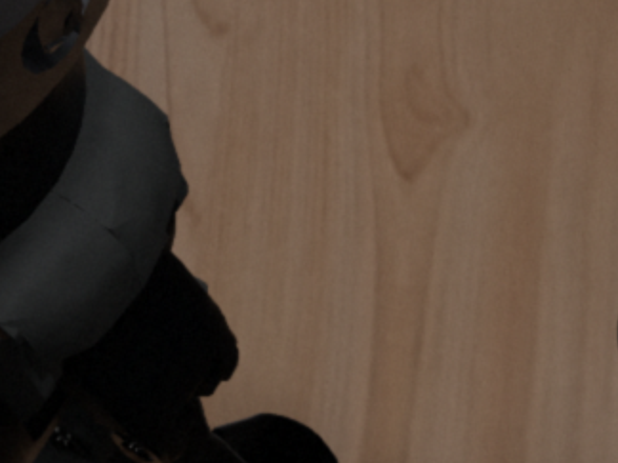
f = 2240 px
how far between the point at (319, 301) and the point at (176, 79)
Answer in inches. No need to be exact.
It's about 3 inches.
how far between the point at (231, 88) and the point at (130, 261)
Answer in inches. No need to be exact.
It's about 15 inches.
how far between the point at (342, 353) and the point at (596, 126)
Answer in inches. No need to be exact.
It's about 4 inches.
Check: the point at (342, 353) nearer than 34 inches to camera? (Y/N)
Y
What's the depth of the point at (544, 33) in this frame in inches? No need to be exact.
Somewhere near 27 inches.
